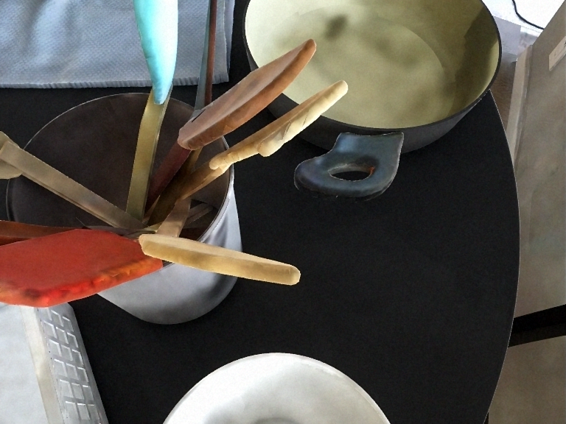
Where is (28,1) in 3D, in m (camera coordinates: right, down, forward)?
(-0.327, -0.271, 0.509)

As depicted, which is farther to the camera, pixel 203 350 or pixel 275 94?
pixel 203 350

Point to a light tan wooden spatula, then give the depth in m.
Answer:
(286, 126), 0.128 m

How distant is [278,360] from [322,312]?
0.362 ft

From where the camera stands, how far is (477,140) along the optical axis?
451 millimetres

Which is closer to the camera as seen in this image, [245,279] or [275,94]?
[275,94]

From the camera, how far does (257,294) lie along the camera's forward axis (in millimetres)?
367

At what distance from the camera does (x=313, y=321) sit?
359mm

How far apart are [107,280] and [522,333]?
0.636 meters

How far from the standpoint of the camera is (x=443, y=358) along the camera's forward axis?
34.9 centimetres

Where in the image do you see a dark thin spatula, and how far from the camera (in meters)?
(208, 76), 0.236 meters

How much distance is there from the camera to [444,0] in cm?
48.1

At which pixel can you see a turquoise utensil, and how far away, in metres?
(162, 68), 0.224 metres

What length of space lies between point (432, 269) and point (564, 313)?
0.285 metres

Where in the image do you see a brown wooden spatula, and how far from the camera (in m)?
[235, 103], 0.173 m

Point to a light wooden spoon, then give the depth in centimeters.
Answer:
[47,177], 24.6 centimeters

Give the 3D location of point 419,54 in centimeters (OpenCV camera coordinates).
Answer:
(17.2, -19.9, 49.9)

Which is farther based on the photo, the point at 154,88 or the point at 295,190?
the point at 295,190

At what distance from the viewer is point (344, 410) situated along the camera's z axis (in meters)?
0.274

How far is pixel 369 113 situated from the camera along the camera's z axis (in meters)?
0.456

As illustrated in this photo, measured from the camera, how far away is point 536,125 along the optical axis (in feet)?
3.933

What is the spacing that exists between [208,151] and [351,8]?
0.351 meters
